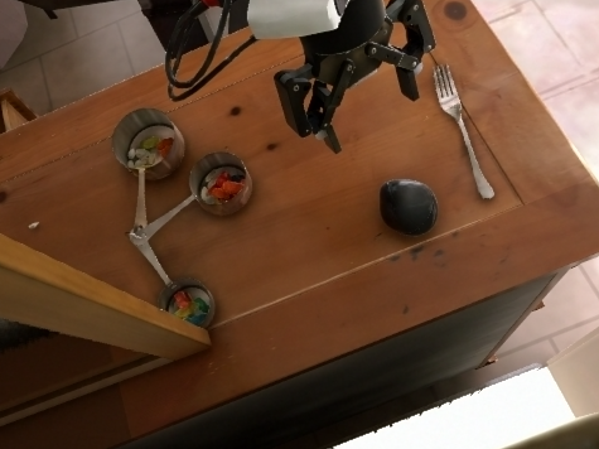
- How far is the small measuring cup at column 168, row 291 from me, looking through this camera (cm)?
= 65.7
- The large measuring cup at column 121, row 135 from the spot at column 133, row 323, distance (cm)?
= 36.3
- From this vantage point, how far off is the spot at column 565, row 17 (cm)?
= 176.5
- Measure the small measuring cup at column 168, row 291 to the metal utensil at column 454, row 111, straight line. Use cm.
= 40.1
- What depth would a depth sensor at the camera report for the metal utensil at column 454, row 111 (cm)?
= 70.3
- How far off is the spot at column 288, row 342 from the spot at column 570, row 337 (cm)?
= 103.9
